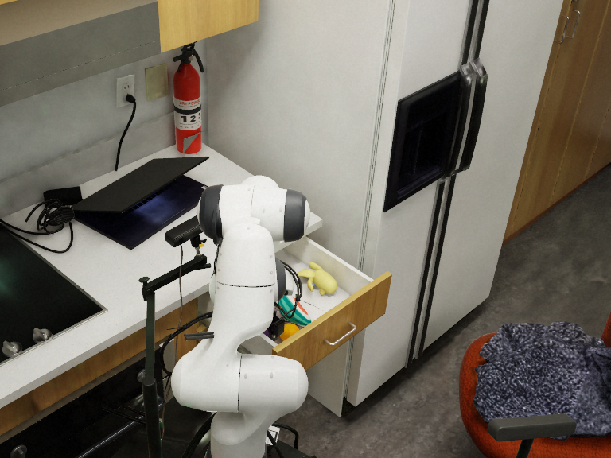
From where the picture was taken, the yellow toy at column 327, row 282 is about 2.31 metres away.
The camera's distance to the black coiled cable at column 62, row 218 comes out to 2.22 metres.
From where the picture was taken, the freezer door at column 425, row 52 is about 2.07 metres away.
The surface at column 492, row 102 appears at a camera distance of 2.50 metres.
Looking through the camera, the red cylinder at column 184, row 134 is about 2.56 metres away.
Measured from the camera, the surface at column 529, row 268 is 3.64 metres away.
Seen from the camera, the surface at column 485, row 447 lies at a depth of 2.26 metres.
